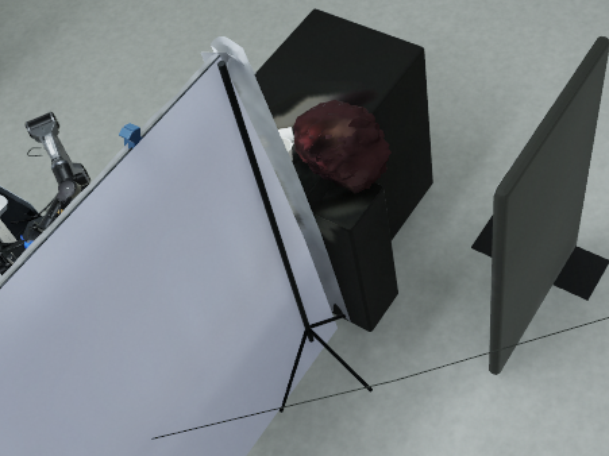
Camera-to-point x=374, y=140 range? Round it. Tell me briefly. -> Roughly 3.1 m from the viewpoint.
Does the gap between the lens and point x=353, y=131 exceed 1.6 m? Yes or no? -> yes
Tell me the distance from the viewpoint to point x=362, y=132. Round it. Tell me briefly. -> Close to 3.1 m.
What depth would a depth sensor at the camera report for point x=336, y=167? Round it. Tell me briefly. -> Depth: 3.0 m.
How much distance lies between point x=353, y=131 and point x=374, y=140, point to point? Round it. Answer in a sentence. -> It comes to 0.1 m.
